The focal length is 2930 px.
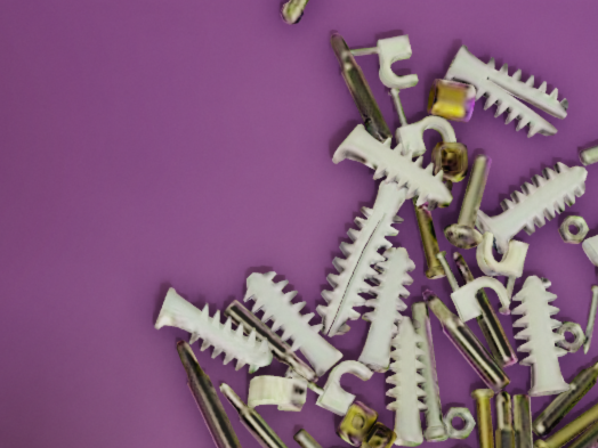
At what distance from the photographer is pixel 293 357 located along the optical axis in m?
0.699

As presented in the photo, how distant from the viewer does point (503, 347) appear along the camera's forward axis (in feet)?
2.328

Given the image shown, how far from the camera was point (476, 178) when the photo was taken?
71.9 centimetres

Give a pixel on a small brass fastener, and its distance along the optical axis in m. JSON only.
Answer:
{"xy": [457, 100], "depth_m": 0.718}

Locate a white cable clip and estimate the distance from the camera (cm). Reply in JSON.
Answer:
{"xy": [399, 48], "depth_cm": 72.3}

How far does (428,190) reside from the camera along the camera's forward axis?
2.331ft

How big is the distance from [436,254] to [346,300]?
0.98 inches

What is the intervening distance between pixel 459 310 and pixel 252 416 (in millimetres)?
57

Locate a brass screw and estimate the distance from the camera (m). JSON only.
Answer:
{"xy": [484, 445], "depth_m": 0.704}

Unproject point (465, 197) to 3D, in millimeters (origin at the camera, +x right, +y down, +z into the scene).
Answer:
(41, -6, 718)

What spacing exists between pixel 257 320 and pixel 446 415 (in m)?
0.051

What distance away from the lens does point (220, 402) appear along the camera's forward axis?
0.694m

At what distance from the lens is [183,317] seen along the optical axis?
69.4cm

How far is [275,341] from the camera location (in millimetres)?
699

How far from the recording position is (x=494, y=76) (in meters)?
0.726

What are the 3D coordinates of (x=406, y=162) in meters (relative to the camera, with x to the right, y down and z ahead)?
(0.026, -0.015, 0.713)

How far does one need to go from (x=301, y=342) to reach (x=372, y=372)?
1.8 cm

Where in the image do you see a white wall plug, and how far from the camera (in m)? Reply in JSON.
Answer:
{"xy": [387, 296], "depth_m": 0.706}
